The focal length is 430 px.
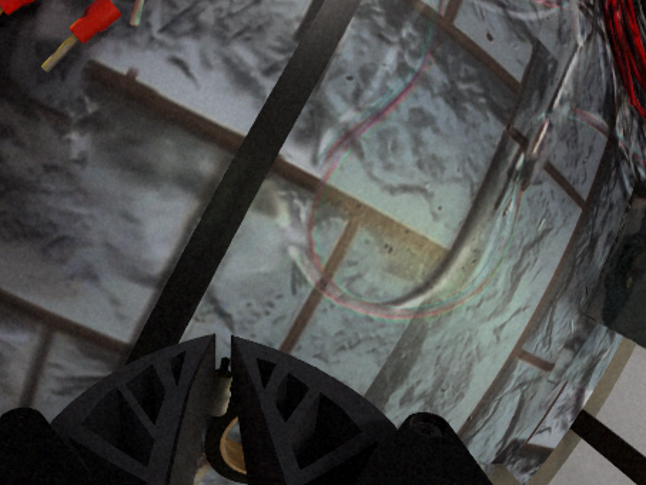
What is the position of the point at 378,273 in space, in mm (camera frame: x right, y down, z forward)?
(24, 13, 185)

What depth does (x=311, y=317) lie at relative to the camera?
179 mm

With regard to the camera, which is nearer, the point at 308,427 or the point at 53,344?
the point at 308,427

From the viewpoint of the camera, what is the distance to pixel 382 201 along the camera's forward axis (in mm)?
176

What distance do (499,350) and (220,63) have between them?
0.209 meters

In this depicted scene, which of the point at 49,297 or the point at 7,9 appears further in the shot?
the point at 49,297

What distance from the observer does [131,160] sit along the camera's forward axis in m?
0.137

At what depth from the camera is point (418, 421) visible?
0.208 ft

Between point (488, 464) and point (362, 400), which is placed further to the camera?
point (488, 464)

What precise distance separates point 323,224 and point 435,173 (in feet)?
0.185

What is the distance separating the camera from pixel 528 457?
0.943ft

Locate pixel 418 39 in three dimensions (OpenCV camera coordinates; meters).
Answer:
(0.043, -0.084, 0.163)

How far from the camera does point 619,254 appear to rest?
24.4cm

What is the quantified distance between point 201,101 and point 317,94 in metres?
0.044

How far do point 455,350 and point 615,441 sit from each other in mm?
310

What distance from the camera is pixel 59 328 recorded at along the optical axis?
0.143 metres

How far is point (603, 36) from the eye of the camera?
0.205 m

